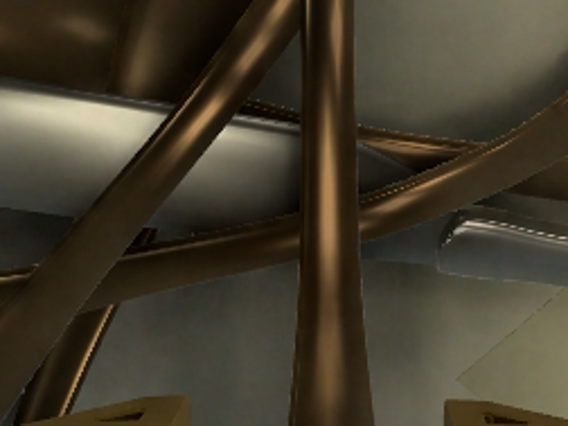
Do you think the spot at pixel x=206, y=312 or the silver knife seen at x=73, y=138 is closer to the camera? silver knife seen at x=73, y=138
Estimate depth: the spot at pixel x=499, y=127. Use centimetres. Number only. 17.4
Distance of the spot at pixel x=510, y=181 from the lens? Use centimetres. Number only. 15.9
